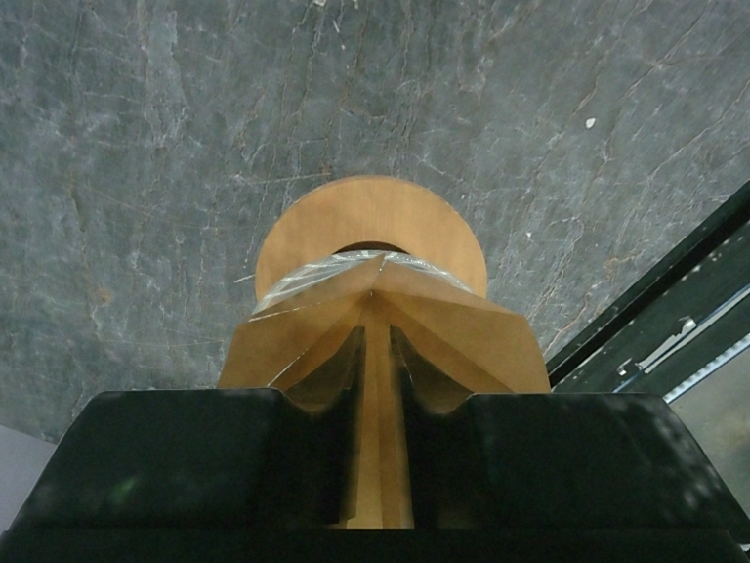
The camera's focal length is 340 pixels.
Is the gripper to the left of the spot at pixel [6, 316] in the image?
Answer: No.
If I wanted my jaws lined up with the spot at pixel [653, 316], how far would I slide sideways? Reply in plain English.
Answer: Close to 290 millimetres to the right.
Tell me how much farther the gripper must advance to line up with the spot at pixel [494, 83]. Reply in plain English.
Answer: 204 millimetres along the approach axis.
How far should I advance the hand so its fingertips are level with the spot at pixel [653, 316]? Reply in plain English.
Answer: Around 124 millimetres to go.
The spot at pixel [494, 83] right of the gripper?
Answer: Yes.
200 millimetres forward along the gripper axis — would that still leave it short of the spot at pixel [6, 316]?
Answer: No.
